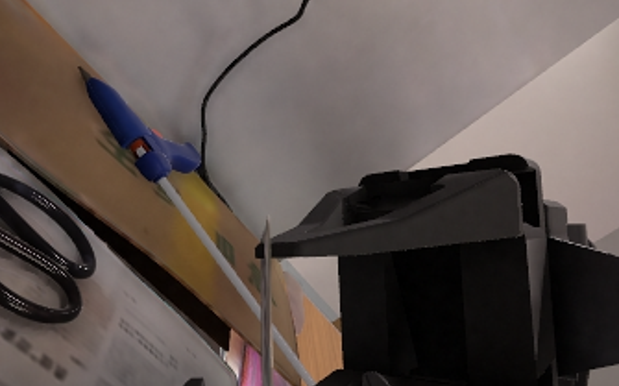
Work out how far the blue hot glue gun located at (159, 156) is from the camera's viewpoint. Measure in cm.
40.8
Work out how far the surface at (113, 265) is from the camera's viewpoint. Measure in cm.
31.9
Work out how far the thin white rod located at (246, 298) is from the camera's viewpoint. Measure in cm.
40.0
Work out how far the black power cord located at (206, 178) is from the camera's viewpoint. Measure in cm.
51.4
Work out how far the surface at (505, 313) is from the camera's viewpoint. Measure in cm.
15.9
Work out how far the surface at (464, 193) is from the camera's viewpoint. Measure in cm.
14.4
